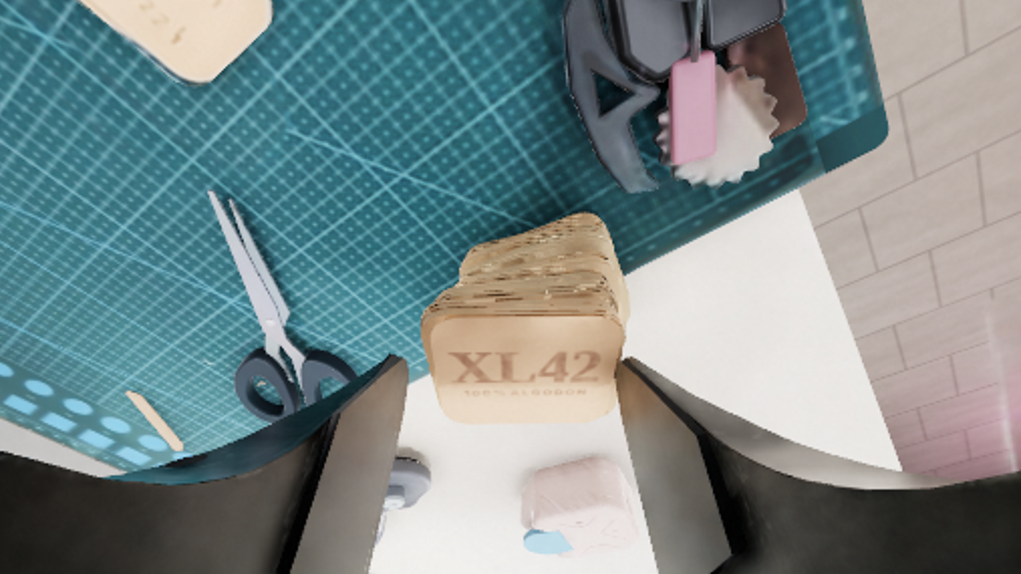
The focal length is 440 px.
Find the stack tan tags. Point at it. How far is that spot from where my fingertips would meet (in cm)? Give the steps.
Where the fingertips would meet: at (509, 355), depth ≈ 14.0 cm
Stack tan tags: at (560, 371), depth ≈ 14.5 cm
Forward = object depth − fingertip depth = 14.5 − 14.0 = 0.5 cm
Right of the fingertips ≈ 1.7 cm
Down from the fingertips ≈ 0.7 cm
Distance = √(forward² + right² + down²) = √(0.5² + 1.7² + 0.7²) = 1.9 cm
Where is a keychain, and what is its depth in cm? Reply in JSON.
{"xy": [713, 103], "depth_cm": 13.4}
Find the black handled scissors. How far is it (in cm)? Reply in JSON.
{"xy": [256, 361], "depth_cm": 21.4}
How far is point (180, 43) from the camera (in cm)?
13.6
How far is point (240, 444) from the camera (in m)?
0.08
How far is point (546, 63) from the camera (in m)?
0.14
